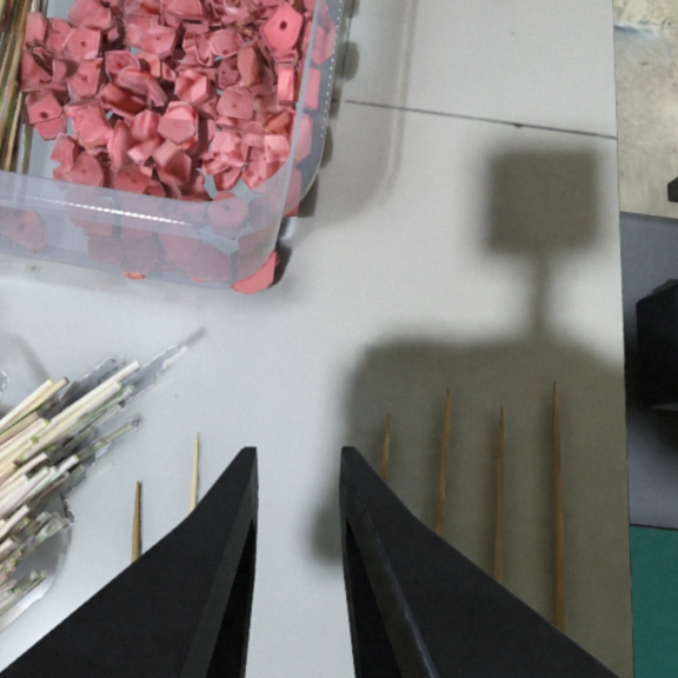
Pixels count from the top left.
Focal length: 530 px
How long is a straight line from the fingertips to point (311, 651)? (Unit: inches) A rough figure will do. Measured from the fingertips, point (311, 651) is 5 inches away.
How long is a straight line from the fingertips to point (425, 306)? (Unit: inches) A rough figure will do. Measured from the fingertips, point (425, 306) is 5 inches away.
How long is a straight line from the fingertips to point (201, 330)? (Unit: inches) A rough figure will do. Measured from the fingertips, point (201, 330) is 5 inches away.
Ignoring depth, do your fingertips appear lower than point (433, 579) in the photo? No.
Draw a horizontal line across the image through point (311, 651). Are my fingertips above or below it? The fingertips appear above point (311, 651) in the image.
